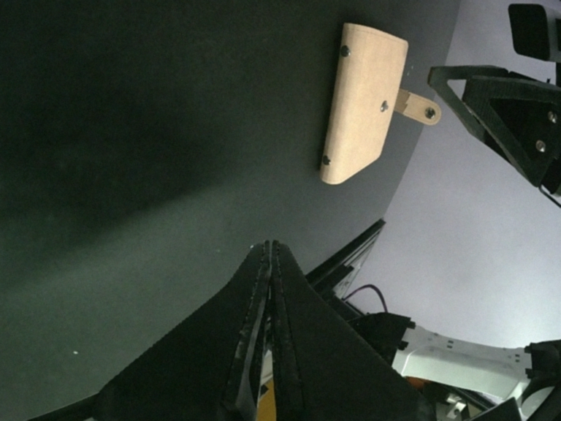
[request] Is the beige card holder seen at <353, 149> out past 70 millimetres from the camera? Yes or no?
[reply] Yes
[request] what is distance of point <487, 374> to the camera
(in millimetres) Leave out the unit.
[reply] 174
[request] Estimate the depth separation of point <432, 118> relative to point <292, 80>. (in millimetres) Leave out the unit.
[reply] 59
[request] Let me know the depth of point <128, 212>. (in millimetres) Leave out the unit.
[reply] 82
[request] How distant is the beige card holder seen at <353, 149> from point <292, 80> in millimetres? Leave out the unit.
[reply] 66
[request] How much distance separates the camera from point <223, 243> in millimetres? Leave out the unit.
[reply] 139
[request] What's the spatial distance between point <432, 118> and point <128, 212> in millimetres? Leave out the unit.
[reply] 219
[request] Pick the farther one: point <79, 291> or point <266, 143>.
[reply] point <266, 143>
